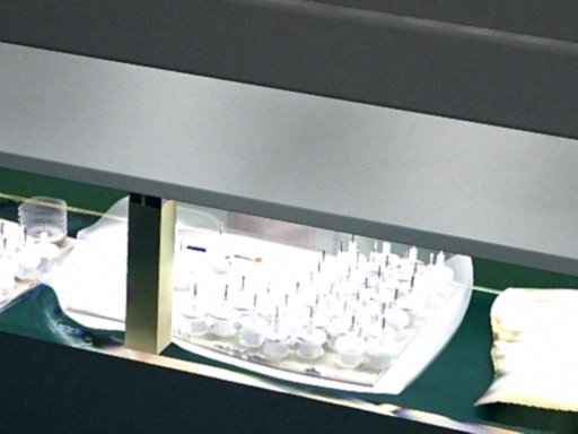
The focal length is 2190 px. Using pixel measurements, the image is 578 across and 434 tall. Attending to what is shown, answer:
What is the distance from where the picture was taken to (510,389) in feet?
8.04

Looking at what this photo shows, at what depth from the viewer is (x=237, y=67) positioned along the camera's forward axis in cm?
151.6

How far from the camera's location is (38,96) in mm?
2089

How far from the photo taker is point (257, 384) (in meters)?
2.48

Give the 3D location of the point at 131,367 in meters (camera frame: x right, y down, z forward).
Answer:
(-0.081, 0.078, 1.125)

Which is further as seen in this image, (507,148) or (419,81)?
(507,148)

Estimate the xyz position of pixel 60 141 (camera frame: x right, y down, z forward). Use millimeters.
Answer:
(-207, -68, 1980)

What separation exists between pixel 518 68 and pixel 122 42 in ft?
0.94

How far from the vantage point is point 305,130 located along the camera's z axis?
203.7 cm

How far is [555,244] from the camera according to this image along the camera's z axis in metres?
1.81

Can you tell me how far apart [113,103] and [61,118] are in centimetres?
6.5

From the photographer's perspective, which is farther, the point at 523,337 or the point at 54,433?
the point at 523,337

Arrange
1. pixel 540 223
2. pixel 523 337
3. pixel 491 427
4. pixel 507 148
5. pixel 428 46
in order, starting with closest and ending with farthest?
pixel 428 46, pixel 540 223, pixel 507 148, pixel 491 427, pixel 523 337

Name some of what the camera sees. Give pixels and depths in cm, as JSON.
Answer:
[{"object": "upright post", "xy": [157, 293], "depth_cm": 251.1}]

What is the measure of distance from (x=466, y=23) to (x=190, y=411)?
469 millimetres

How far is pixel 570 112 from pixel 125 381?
0.45 m

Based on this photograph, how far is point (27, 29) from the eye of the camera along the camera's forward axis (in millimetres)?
1566

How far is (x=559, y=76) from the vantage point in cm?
143.3
